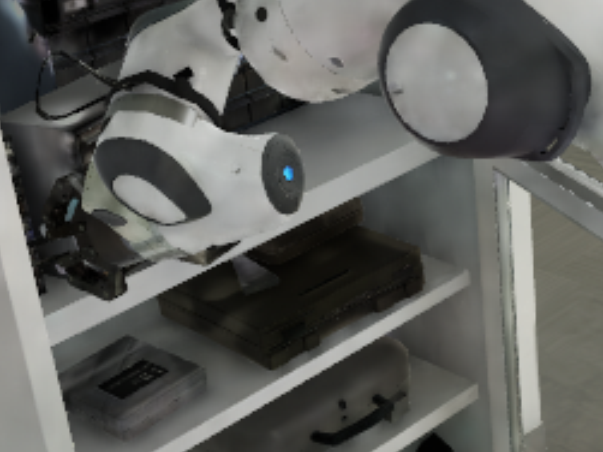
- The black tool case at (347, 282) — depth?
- About 1.72 m.
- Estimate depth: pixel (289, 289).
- About 1.72 m.
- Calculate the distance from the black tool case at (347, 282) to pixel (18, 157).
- About 0.55 m.
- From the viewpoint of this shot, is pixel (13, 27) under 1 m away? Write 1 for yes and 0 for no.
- 0
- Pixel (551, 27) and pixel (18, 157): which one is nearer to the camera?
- Pixel (551, 27).
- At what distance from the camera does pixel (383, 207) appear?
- About 1.94 m.
